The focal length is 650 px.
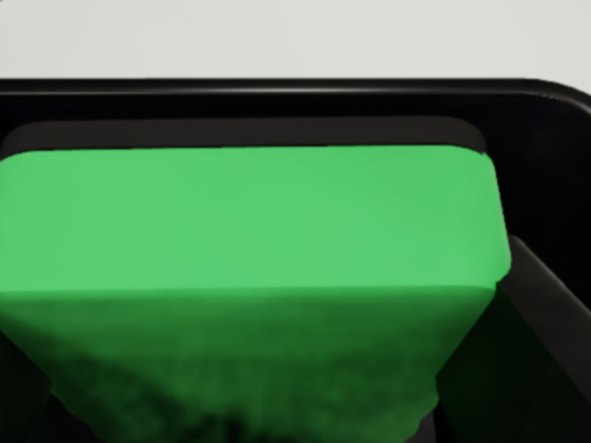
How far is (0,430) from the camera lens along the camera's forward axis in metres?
0.07

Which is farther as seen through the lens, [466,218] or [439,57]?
[439,57]

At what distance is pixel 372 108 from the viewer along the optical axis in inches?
3.83

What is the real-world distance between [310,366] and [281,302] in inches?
0.77

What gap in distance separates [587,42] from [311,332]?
0.765ft

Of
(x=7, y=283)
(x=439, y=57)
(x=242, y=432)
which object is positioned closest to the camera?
(x=7, y=283)

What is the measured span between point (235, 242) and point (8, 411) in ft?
0.10

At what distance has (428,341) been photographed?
72 millimetres

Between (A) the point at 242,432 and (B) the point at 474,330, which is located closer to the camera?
(B) the point at 474,330

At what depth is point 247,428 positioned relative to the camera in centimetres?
10.6

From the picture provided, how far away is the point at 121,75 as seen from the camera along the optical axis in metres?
0.24

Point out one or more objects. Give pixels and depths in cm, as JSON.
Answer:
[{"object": "green board eraser", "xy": [287, 314], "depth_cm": 6.4}]

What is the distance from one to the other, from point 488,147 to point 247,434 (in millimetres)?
62

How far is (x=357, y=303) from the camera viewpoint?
62mm

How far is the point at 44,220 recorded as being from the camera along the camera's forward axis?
0.06m

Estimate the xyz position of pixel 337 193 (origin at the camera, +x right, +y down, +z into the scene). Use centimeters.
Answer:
(0.4, -0.3, 6.4)

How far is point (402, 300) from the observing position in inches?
2.43

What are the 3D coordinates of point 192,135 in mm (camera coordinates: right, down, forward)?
(-11, -9, 67)
